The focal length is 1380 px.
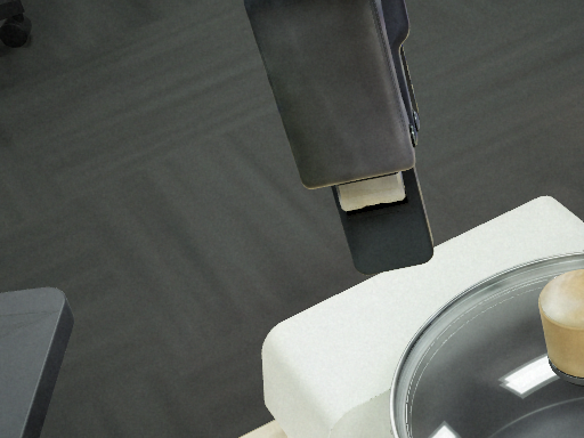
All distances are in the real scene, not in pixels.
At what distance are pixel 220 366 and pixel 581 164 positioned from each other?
25.02 inches

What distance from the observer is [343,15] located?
0.293 m

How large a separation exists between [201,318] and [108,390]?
0.573 ft

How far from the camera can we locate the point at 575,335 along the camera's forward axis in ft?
1.702

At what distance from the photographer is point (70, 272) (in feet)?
7.099

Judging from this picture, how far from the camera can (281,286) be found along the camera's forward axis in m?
2.016

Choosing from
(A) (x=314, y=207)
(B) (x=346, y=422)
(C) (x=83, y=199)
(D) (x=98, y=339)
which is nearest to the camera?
(B) (x=346, y=422)

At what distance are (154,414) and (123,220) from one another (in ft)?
1.570

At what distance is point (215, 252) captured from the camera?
2120 millimetres

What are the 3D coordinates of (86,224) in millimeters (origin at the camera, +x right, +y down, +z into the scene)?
(-337, 8, 2263)

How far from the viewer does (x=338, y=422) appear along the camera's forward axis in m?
0.618

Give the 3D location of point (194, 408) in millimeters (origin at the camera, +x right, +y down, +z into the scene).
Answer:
(-130, 253, 1846)

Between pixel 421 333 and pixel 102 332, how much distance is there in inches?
57.66

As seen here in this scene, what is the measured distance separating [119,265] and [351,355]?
5.030 feet

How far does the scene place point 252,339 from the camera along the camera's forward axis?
193.5cm

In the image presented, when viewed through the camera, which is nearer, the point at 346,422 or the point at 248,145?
the point at 346,422

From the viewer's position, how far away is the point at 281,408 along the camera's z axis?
67.2 centimetres

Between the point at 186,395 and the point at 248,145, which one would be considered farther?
the point at 248,145

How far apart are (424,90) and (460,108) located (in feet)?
0.311

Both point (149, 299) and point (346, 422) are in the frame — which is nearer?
point (346, 422)

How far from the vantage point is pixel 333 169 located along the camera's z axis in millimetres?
320

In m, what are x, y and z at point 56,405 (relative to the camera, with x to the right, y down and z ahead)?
(-0.326, 0.258, 1.914)

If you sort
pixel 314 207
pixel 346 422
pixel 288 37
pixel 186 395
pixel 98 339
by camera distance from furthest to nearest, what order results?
pixel 314 207
pixel 98 339
pixel 186 395
pixel 346 422
pixel 288 37
